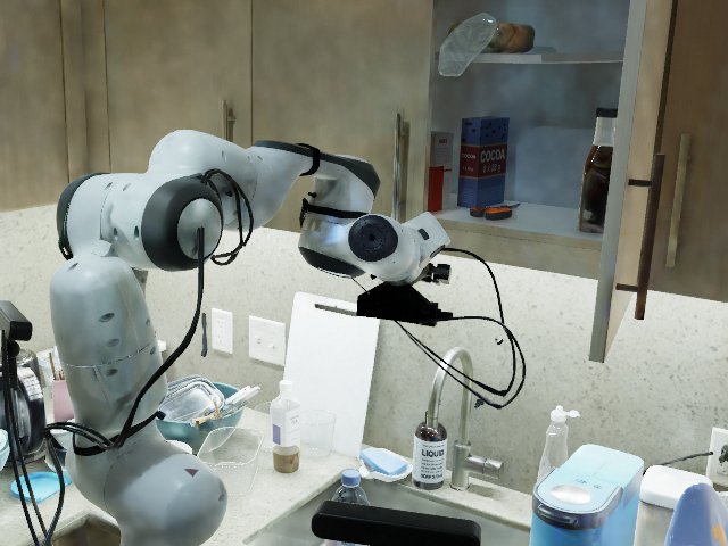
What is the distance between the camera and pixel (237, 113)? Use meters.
1.79 m
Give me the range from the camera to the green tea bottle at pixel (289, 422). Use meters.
1.96 m
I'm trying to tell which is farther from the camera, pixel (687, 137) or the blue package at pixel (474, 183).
The blue package at pixel (474, 183)
